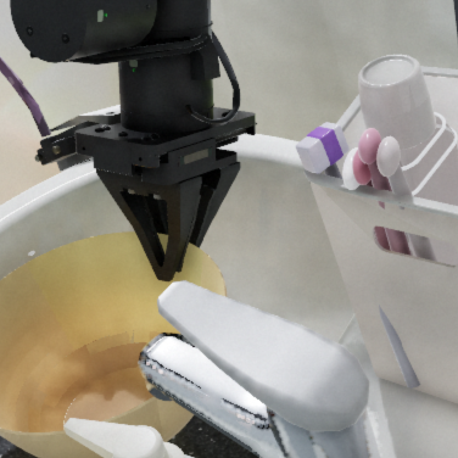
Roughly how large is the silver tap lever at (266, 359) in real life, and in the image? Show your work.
True size: about 10.8 cm
Endpoints: (157, 304), (366, 409)
Size in pixels = sqrt((366 - 157)^2 + (409 - 304)^2) = 234 px
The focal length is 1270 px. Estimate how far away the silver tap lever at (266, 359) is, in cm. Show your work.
Depth = focal length * true size / size in pixels = 1270 * 10.8 / 234 = 58.6 cm
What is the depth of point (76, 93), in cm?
260.7
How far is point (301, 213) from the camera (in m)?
0.865
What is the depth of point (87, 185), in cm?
88.4
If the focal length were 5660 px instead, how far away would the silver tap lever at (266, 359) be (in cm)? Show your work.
Depth = focal length * true size / size in pixels = 5660 * 10.8 / 234 = 261.2 cm
